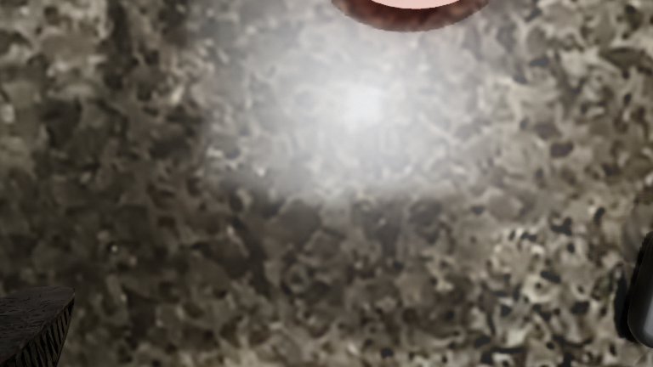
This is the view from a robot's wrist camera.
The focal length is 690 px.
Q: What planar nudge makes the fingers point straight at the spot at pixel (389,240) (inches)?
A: 3.3 inches to the right / 1.9 inches down.
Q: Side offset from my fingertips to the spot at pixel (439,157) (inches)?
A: 4.0 inches to the right.
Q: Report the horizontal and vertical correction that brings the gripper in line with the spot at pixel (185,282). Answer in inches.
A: 0.0 inches to the right / 2.6 inches down.
